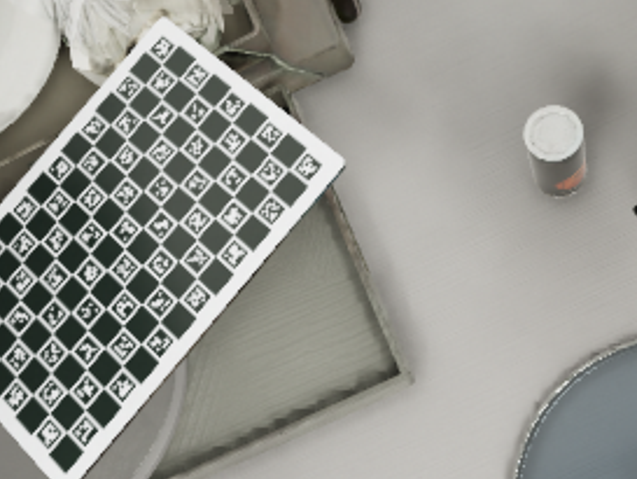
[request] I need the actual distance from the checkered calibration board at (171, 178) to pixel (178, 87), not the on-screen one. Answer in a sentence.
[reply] It comes to 72 millimeters.
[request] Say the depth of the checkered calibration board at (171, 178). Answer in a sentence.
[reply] It's roughly 831 millimeters from the lens.
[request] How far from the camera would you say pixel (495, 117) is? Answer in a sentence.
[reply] It's 894 millimeters away.
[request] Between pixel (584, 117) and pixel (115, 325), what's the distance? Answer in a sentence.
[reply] I get 388 millimeters.
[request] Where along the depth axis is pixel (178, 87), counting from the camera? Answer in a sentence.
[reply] That's 849 millimeters.
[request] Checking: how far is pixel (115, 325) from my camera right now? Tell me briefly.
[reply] 814 millimeters or so.
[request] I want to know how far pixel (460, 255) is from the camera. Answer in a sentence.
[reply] That's 873 millimeters.
